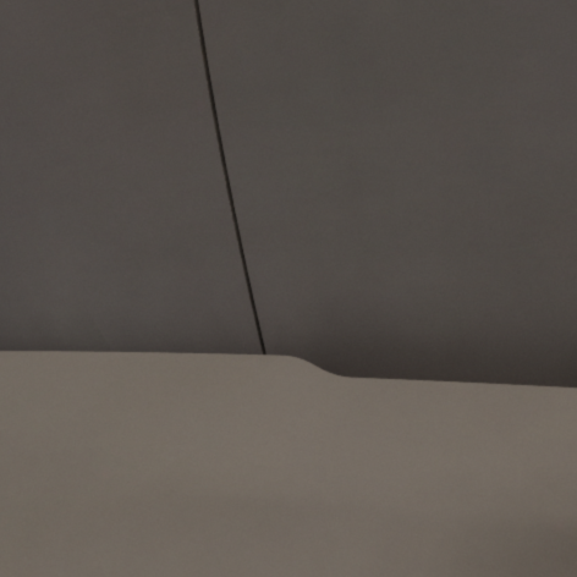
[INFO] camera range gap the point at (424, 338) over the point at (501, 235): 6.6 centimeters
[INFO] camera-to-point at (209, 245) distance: 50.1 centimeters
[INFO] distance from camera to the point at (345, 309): 50.0 centimeters
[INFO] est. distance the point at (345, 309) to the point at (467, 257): 10.7 centimeters
